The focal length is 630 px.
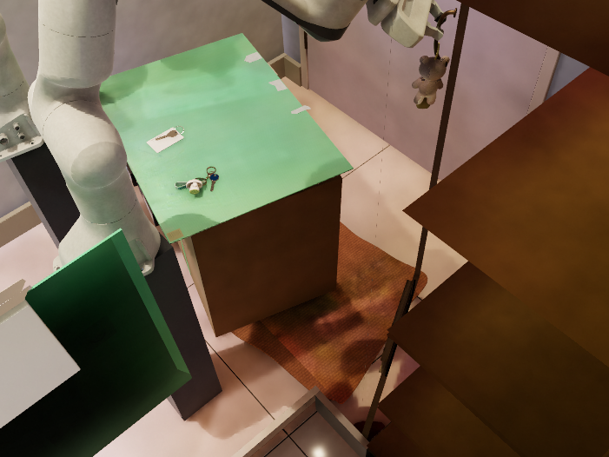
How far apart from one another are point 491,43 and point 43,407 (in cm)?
149.3

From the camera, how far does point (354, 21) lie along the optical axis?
2.22 m

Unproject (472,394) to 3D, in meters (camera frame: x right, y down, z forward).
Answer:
(0.288, 0.285, 1.107)

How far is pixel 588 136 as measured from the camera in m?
0.99

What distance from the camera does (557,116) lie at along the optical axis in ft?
3.33

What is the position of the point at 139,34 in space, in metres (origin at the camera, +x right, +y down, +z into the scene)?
(-0.567, -0.667, 2.150)

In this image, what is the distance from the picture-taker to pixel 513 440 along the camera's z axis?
1056 millimetres

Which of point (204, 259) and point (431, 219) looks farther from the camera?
point (204, 259)

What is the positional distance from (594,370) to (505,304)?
0.606 ft

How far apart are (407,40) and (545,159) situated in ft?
1.20

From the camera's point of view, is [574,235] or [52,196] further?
[52,196]

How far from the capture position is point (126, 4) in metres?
2.05

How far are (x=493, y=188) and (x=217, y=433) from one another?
1208 millimetres

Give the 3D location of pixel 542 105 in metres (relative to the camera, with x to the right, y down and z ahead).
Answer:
(0.381, -0.197, 1.033)

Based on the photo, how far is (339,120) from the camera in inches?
101.85

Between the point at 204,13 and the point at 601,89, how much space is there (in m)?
1.60

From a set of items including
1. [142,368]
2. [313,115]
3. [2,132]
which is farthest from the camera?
[313,115]

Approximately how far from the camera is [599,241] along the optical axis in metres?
0.86

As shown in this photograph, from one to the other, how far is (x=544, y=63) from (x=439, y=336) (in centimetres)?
91.6

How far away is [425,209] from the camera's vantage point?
91.1 cm

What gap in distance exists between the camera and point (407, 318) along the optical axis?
1202 mm

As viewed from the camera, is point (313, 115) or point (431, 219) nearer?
point (431, 219)

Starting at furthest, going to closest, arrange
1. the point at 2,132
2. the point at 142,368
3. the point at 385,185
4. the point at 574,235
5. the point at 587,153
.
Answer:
the point at 385,185
the point at 2,132
the point at 142,368
the point at 587,153
the point at 574,235
